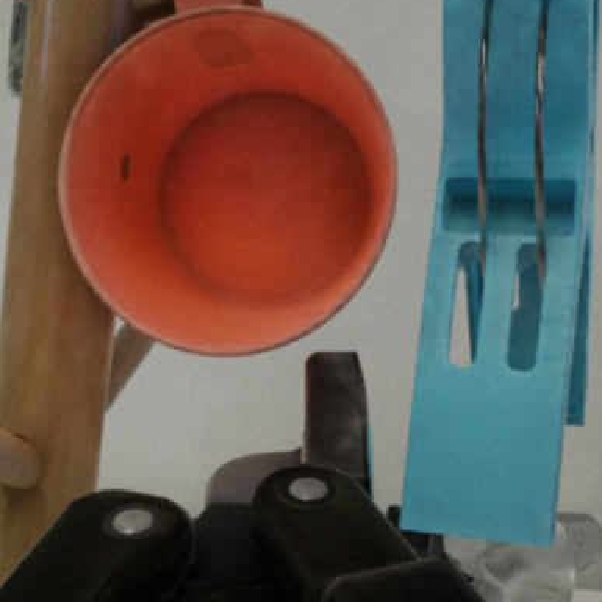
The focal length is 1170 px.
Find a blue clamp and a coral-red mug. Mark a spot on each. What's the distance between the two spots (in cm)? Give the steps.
Blue clamp: pixel (538, 204), depth ≈ 17.0 cm
Coral-red mug: pixel (232, 132), depth ≈ 23.3 cm
Difference in the image plane ≈ 4.8 cm
Depth difference = 23.3 - 17.0 = 6.3 cm
Total distance = sqrt(difference in the image plane^2 + depth difference^2) = sqrt(4.8^2 + 6.3^2) = 7.9 cm
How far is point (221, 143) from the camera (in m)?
0.233
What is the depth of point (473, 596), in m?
0.097
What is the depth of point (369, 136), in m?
0.211
